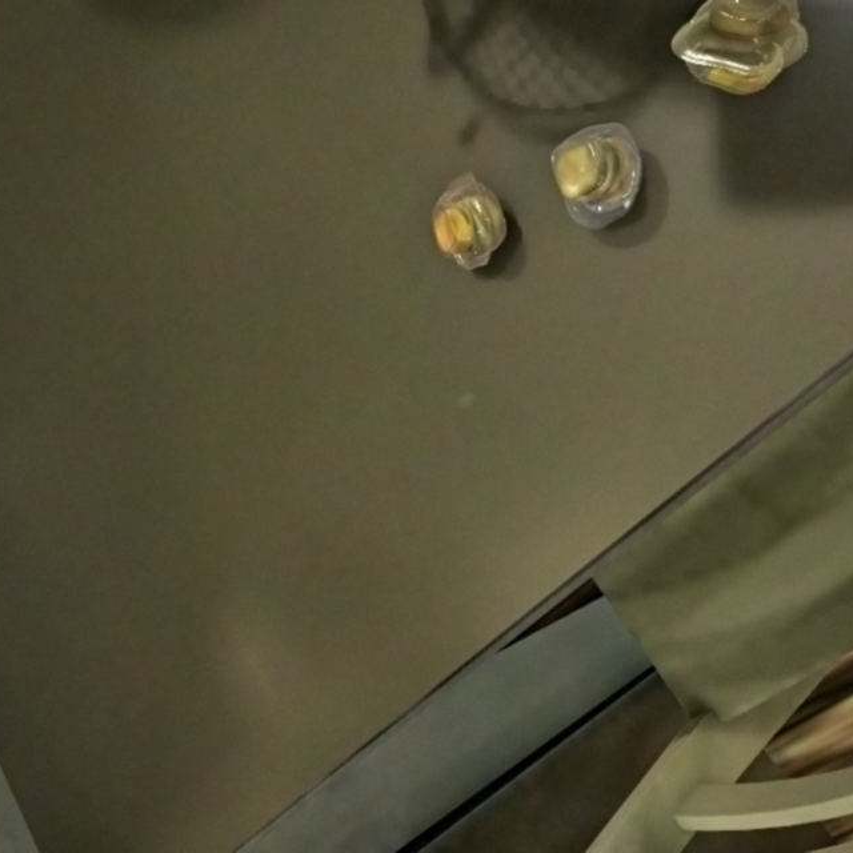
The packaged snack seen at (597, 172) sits 39.5 centimeters from the camera.
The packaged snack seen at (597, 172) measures 3.6 centimeters across.
